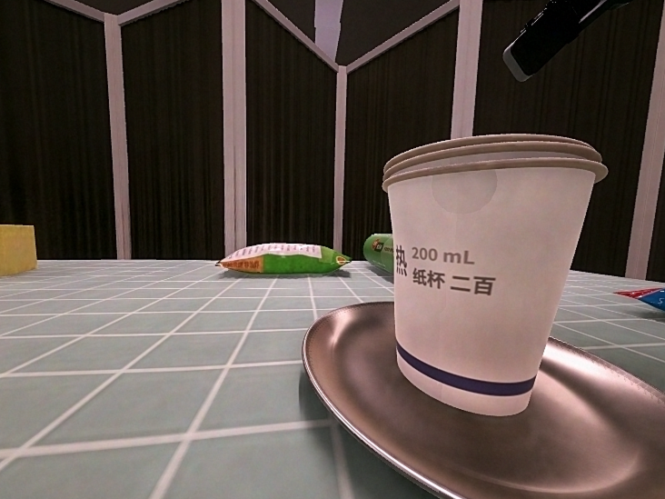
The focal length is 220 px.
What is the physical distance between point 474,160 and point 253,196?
2.353 feet

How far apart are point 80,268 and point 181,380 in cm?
43.7

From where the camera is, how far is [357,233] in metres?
0.966

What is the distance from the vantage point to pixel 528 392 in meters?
0.081

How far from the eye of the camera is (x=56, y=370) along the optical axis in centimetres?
10.1

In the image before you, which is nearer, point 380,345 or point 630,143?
point 380,345

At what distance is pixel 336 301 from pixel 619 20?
1144 millimetres

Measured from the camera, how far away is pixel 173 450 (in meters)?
0.066

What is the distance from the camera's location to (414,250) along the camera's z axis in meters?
0.086

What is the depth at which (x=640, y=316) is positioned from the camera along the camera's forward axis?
201 millimetres

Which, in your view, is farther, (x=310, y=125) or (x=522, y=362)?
(x=310, y=125)

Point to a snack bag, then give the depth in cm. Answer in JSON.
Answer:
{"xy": [664, 300], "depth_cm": 18.9}

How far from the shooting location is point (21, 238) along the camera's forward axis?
12.47 inches

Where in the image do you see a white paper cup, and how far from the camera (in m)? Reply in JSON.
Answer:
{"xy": [461, 295], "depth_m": 0.076}

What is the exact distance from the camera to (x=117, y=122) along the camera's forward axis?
0.772m

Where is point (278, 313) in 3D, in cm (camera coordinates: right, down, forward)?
(-4.5, 5.3, 18.1)

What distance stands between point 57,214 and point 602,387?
1.200m

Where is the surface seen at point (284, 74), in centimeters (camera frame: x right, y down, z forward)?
(-16.3, -59.6, 77.1)
